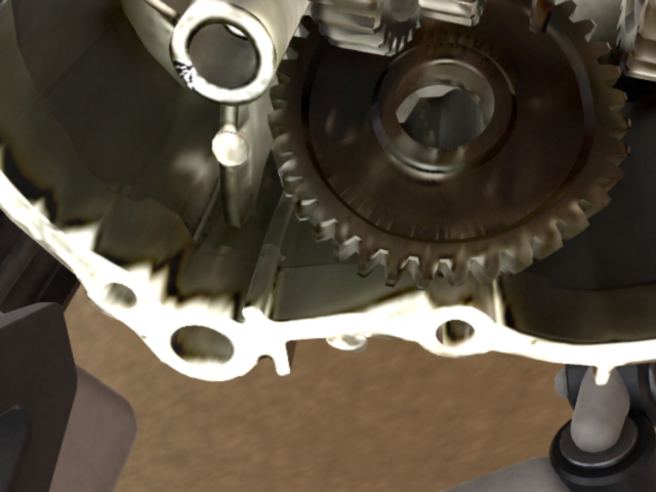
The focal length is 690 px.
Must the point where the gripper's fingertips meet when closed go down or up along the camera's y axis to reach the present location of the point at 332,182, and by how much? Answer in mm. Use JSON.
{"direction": "up", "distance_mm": 26}

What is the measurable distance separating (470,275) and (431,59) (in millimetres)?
46

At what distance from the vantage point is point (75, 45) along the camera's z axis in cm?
15.0

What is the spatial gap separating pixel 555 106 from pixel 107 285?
0.330ft

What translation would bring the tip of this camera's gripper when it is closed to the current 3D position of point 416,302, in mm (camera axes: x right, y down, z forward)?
(9, -2, 43)

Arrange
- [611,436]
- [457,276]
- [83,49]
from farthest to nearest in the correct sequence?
1. [611,436]
2. [83,49]
3. [457,276]

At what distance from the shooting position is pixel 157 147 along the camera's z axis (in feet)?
0.526

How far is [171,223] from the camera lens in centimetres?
15.0

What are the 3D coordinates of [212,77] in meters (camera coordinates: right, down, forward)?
(-0.023, -0.034, 0.139)

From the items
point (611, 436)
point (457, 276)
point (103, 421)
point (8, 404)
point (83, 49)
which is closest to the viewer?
point (8, 404)

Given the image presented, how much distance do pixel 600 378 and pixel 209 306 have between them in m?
0.083

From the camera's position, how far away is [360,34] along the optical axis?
0.120m

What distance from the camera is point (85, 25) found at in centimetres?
15.3

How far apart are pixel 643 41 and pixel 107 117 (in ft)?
0.357

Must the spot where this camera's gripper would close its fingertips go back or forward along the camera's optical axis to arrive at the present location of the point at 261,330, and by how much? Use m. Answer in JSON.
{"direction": "forward", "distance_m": 0.049}

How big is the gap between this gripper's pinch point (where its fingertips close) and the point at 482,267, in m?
0.044

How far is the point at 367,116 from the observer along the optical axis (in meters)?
0.146

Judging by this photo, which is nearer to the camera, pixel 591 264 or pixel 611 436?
pixel 591 264

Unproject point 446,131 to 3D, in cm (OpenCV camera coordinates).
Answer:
(3.1, -3.0, 18.1)

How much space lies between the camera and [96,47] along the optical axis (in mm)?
157

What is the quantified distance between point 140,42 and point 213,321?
0.245 ft

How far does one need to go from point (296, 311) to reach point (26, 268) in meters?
0.417

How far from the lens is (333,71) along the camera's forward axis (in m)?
0.150

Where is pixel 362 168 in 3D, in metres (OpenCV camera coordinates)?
(0.007, -0.016, 0.143)

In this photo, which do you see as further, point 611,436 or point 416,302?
point 611,436

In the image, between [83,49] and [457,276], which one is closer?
[457,276]

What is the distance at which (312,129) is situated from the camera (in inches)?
5.73
